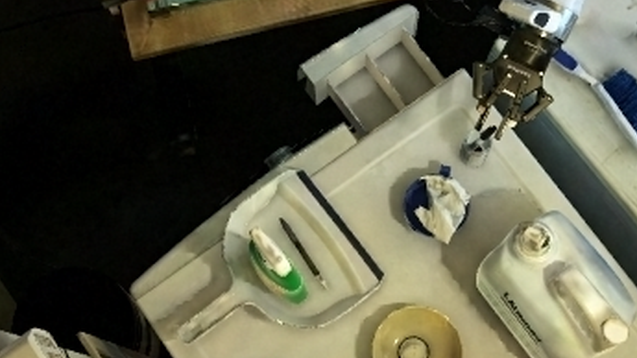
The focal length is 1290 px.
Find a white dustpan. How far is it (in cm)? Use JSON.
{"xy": [357, 268], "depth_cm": 211.6}
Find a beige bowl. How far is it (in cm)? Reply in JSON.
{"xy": [383, 344], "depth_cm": 207.8}
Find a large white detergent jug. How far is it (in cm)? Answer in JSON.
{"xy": [540, 285], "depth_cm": 191.5}
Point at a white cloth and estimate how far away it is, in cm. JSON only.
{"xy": [442, 214], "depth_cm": 206.2}
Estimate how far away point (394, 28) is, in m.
2.238
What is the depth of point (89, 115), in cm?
329.4
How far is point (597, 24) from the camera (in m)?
2.289
